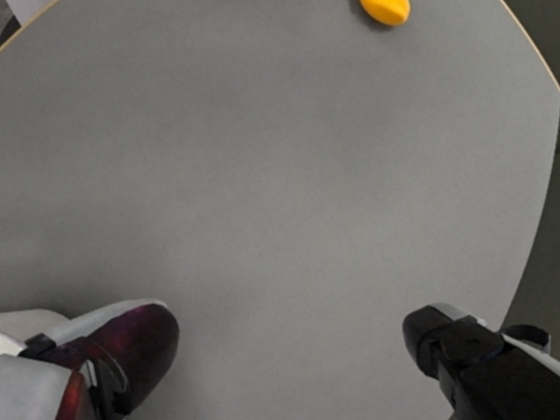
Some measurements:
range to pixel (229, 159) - 230 millimeters
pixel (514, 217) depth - 340 millimeters
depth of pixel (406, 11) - 264 millimeters
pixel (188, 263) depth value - 216 millimeters
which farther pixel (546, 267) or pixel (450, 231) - pixel (546, 267)
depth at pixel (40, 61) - 185 millimeters
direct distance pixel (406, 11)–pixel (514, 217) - 298 millimeters
